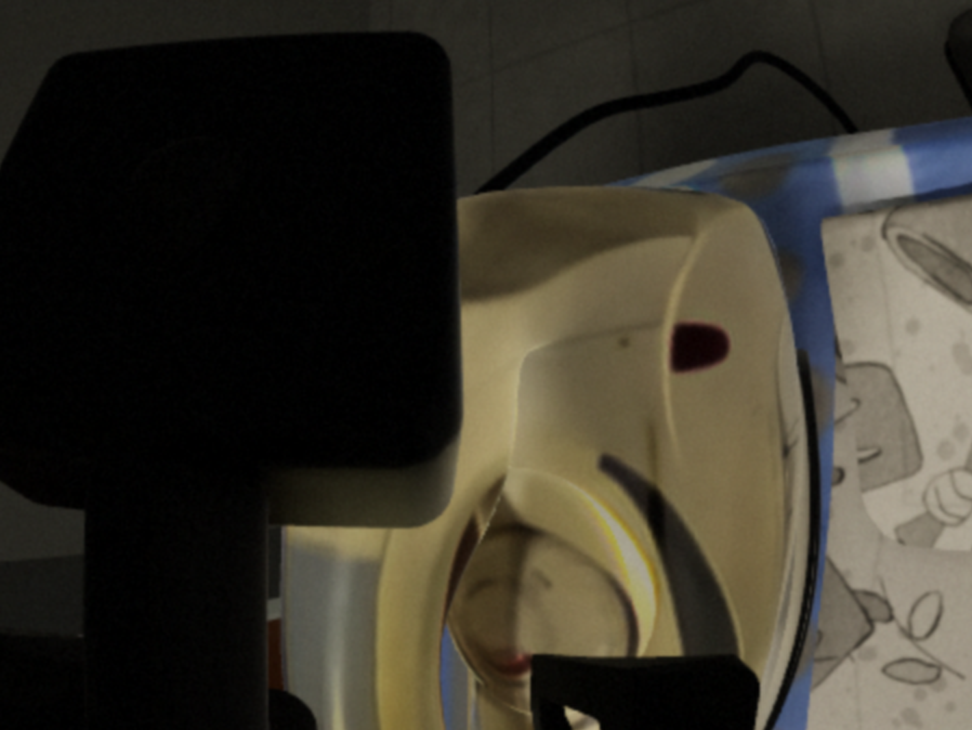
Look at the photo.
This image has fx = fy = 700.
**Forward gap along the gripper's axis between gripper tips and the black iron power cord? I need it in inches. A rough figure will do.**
3 in

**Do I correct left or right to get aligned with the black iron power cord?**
right

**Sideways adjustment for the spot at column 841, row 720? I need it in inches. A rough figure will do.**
6 in right

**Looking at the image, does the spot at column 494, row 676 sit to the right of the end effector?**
yes

